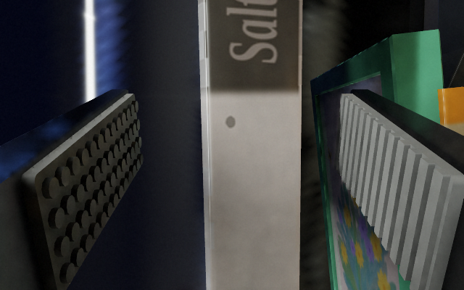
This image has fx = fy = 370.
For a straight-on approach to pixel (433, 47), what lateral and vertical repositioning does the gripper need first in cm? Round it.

Right 7 cm, then up 2 cm

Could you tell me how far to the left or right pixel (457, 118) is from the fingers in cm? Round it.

Right 7 cm

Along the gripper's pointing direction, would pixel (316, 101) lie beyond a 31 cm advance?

No

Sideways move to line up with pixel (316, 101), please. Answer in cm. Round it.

Right 5 cm

